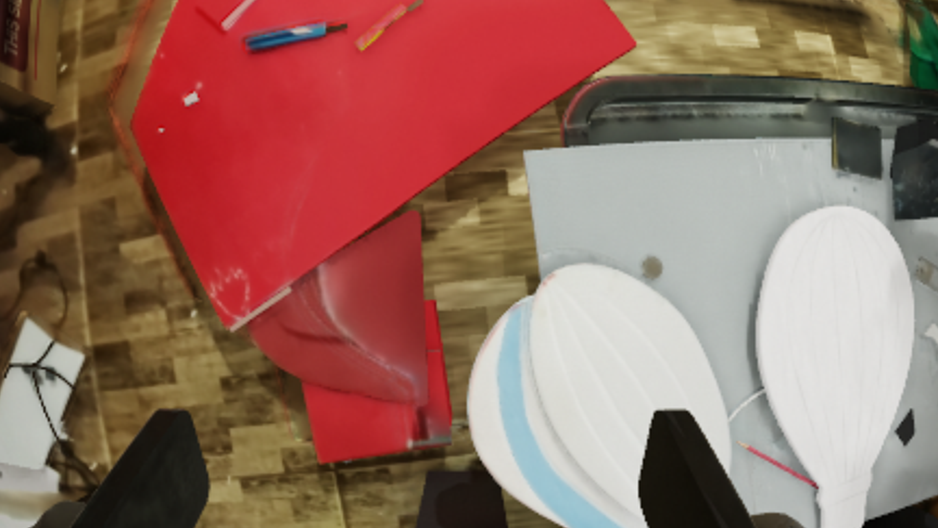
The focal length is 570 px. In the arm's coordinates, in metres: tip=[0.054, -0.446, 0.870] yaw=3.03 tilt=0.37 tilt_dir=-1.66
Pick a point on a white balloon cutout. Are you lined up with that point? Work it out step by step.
White balloon cutout: at (493, 407)
Where the gripper would land: (459, 298)
Error right in the picture ≈ 0.038 m
Error up in the picture ≈ -0.092 m
Picture right, in the arm's axes = (cos(yaw), sin(yaw)) = (cos(3.03), sin(3.03)) = (-0.994, 0.111)
Picture up, in the arm's axes = (-sin(yaw), cos(yaw)) = (-0.111, -0.994)
Move = error right · picture right + error up · picture up = 0.038 · (-0.994, 0.111) + (-0.092) · (-0.111, -0.994) = (-0.028, 0.096) m
New position = tip + move = (0.054, -0.446) + (-0.028, 0.096) = (0.026, -0.350) m
Distance to move = √((-0.028)² + 0.096²) = 0.100 m
Lined up (within 0.02 m)? 0.100 ≥ 0.02, so no
